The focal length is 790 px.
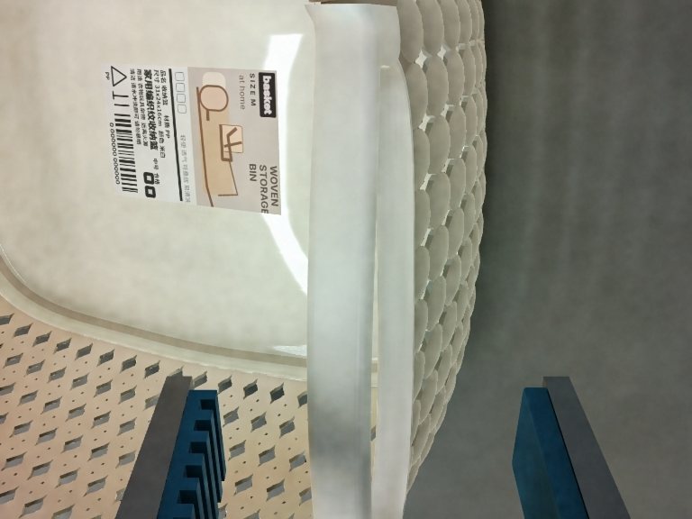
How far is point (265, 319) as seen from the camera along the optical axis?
1.048ft

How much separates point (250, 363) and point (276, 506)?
86 mm

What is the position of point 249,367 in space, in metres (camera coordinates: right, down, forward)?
(-0.040, 0.044, 0.325)

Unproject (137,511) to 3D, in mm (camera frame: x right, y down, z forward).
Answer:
(-24, 29, 92)

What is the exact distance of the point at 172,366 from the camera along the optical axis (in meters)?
0.34

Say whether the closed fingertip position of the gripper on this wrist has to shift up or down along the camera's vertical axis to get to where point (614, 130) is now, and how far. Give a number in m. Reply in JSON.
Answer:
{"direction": "up", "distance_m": 0.064}

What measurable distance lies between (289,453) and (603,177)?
5.56 inches

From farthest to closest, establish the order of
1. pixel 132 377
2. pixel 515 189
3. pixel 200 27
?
pixel 132 377
pixel 200 27
pixel 515 189

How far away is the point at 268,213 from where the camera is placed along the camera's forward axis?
297 mm

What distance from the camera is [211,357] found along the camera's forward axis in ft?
1.10

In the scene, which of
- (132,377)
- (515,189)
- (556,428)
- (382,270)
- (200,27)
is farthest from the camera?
(132,377)

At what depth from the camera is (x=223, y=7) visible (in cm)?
28.0

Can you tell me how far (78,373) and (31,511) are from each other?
14.9 cm

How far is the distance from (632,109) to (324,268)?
0.553 feet

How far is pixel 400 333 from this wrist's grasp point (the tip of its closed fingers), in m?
0.03

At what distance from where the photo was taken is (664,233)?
248 millimetres

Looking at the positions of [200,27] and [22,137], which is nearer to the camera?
[200,27]

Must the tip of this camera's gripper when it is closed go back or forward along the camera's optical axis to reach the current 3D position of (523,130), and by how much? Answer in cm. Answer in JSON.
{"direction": "forward", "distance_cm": 14.2}

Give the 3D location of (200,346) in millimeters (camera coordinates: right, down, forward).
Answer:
(-62, 37, 339)

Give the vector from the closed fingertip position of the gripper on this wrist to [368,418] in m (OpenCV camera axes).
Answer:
(0.000, -0.002, -0.006)

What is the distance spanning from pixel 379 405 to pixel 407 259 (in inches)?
1.24

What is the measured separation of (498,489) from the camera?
0.30m

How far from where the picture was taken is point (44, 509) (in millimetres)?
263

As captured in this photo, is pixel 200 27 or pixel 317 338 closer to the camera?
pixel 317 338

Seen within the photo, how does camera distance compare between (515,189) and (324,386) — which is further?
(515,189)

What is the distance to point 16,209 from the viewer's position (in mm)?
358
